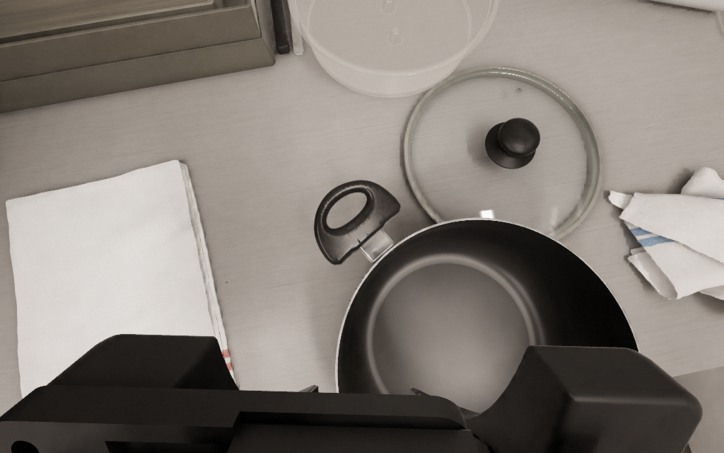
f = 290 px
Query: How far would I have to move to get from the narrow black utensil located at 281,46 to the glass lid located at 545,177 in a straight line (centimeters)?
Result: It comes to 37.4 centimeters.
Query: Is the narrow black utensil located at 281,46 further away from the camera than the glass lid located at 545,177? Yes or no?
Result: yes
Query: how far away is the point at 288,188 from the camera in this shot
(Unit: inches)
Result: 14.4 inches from the camera.
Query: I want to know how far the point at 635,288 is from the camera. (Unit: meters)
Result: The point at 635,288 sits about 0.340 meters away.
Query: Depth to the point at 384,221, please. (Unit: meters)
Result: 0.255 meters from the camera.
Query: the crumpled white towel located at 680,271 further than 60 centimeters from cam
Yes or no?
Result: no
